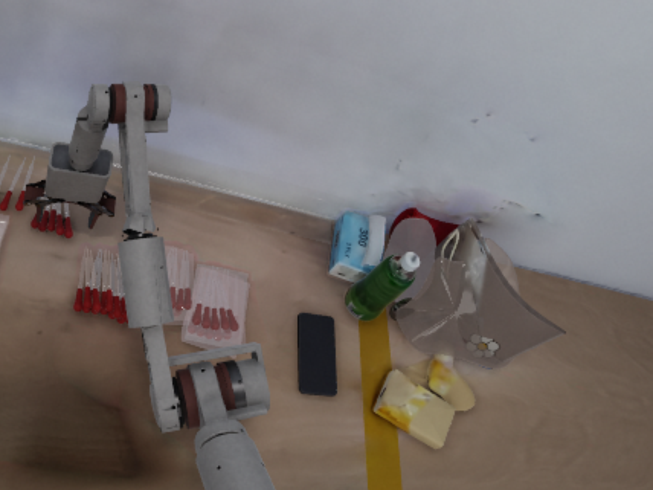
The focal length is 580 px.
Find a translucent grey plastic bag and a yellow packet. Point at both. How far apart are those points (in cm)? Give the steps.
Translucent grey plastic bag: at (432, 325), depth ≈ 106.2 cm
Yellow packet: at (420, 411), depth ≈ 101.6 cm
Difference in the image plane ≈ 15.2 cm
Depth difference = 106.2 - 101.6 = 4.6 cm
Straight-line distance = √(difference in the image plane² + depth difference²) = √(15.2² + 4.6²) = 15.9 cm
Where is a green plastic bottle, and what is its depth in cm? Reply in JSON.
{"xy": [389, 275], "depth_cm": 96.0}
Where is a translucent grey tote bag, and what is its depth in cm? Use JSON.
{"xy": [517, 333], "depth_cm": 104.4}
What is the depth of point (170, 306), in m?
0.610
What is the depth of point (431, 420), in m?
1.020
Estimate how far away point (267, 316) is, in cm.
98.7
